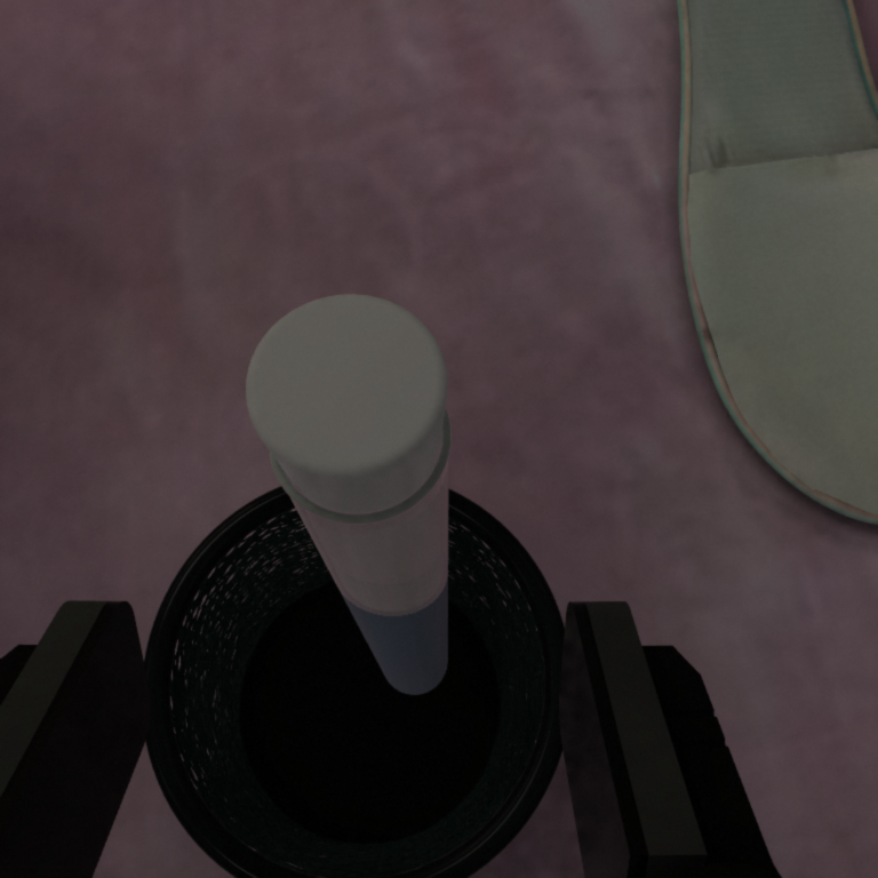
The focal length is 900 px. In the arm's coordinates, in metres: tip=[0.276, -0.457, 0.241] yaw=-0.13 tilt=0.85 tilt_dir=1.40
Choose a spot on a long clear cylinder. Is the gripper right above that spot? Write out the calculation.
Long clear cylinder: pixel (406, 604)
Going straight down, the gripper lands at: (376, 734)
Gap right in the picture ≈ 0.007 m
Gap up in the picture ≈ 0.013 m
Picture right, in the arm's axes = (cos(yaw), sin(yaw)) = (cos(-0.13), sin(-0.13)) = (0.992, -0.130)
Picture up, in the arm's axes = (-sin(yaw), cos(yaw)) = (0.130, 0.992)
Move = gap right × picture right + gap up × picture up = 0.007 × (0.992, -0.130) + 0.013 × (0.130, 0.992) = (0.009, 0.012) m
Target = tip + move = (0.276, -0.457) + (0.009, 0.012) = (0.285, -0.445) m
Distance to move = √(0.009² + 0.012²) = 0.015 m
Lined up (within 0.02 m)? 0.015 < 0.02, so yes
